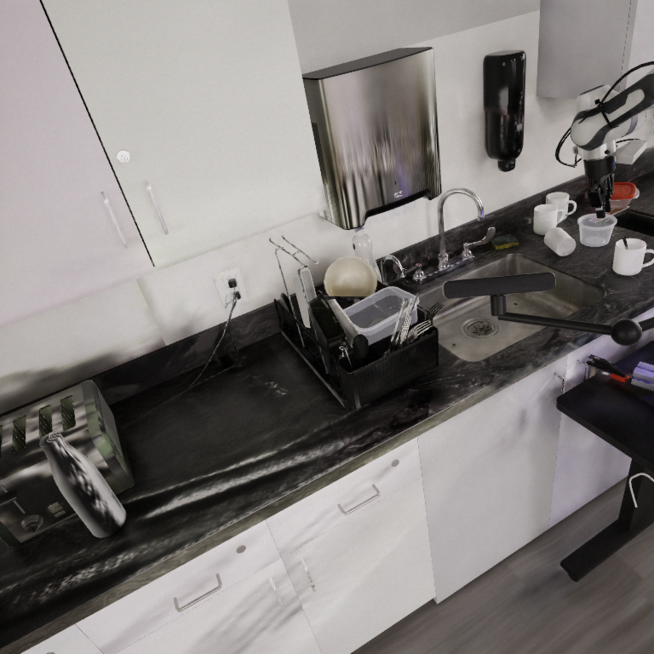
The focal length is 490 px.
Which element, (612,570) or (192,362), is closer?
(192,362)

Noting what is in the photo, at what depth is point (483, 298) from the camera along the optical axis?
68.77 inches

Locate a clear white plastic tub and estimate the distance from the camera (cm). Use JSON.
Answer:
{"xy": [595, 232], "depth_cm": 161.2}

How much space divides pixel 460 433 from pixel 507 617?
756mm

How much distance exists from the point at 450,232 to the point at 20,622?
156.7cm

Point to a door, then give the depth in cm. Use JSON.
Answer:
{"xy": [478, 515], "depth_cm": 147.8}

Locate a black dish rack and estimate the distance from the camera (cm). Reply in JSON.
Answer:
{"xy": [379, 373], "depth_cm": 112.9}

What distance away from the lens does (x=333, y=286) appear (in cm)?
140.9

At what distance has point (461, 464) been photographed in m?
1.32

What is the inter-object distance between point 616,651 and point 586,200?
5.113 feet

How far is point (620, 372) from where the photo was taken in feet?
4.19

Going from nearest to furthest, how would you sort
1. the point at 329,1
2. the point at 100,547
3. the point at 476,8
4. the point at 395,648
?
the point at 100,547, the point at 329,1, the point at 476,8, the point at 395,648

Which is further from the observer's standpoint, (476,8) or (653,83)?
(476,8)

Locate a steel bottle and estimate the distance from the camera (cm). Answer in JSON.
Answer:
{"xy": [83, 475], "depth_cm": 96.0}

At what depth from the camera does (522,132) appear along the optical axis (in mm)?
1545

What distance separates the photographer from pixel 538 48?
157.2 centimetres

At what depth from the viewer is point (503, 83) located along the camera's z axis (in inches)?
57.54

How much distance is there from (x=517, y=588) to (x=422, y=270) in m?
1.11

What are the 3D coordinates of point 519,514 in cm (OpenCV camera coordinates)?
(63.1, 61.4, 160.1)

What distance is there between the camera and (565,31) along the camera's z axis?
1.47 metres

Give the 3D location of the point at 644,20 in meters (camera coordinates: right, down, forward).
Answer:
(0.843, -0.816, 1.300)
